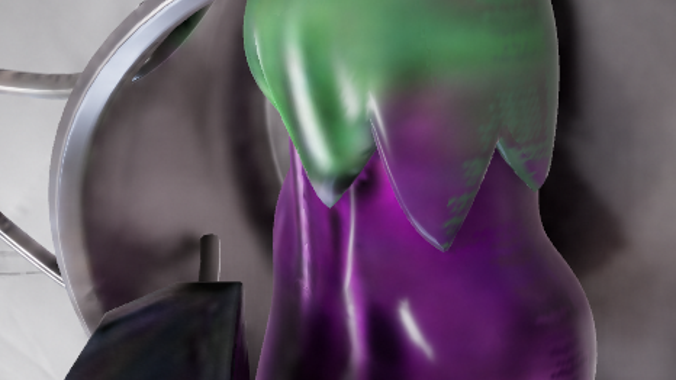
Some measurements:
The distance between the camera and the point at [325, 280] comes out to 0.08 m.
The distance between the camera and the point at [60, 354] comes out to 0.17 m.
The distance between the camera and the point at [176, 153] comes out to 0.10 m.
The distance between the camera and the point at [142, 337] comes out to 0.07 m.
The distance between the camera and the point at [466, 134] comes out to 0.07 m.
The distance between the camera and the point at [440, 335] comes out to 0.07 m.
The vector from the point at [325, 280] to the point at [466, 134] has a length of 0.02 m.
